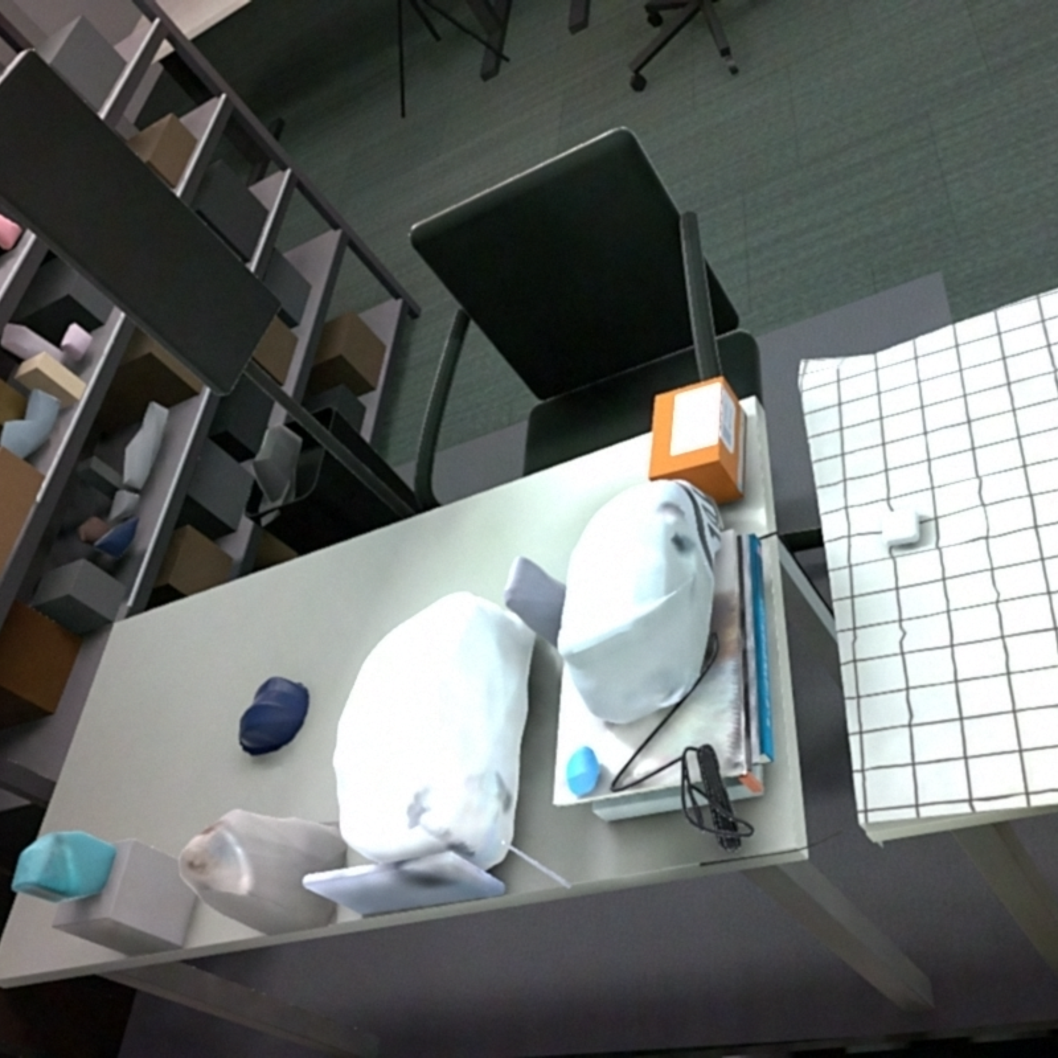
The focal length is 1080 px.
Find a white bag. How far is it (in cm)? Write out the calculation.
Location: (456, 746)
Endpoints: (341, 718), (521, 739)
Size in pixels = √((521 − 341)² + (739 − 718)²) = 181 px
Physical size ≈ 20.4 cm
Depth = focal length × physical size ÷ size in pixels = 1080 × 20.4 ÷ 181 = 121.7 cm
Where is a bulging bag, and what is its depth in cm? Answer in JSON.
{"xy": [623, 620], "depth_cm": 103.6}
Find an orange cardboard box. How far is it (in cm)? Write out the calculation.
Location: (697, 429)
Endpoints: (652, 438), (745, 441)
Size in pixels = √((745 − 652)² + (441 − 438)²) = 93 px
Physical size ≈ 11.8 cm
Depth = focal length × physical size ÷ size in pixels = 1080 × 11.8 ÷ 93 = 137.0 cm
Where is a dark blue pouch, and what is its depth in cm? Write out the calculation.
Location: (282, 722)
Endpoints: (252, 756), (294, 682)
Size in pixels = √((294 − 252)² + (756 − 682)²) = 85 px
Physical size ≈ 11.7 cm
Depth = focal length × physical size ÷ size in pixels = 1080 × 11.7 ÷ 85 = 148.7 cm
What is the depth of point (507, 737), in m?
1.18
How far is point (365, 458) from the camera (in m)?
2.38
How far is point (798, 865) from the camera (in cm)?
122.0
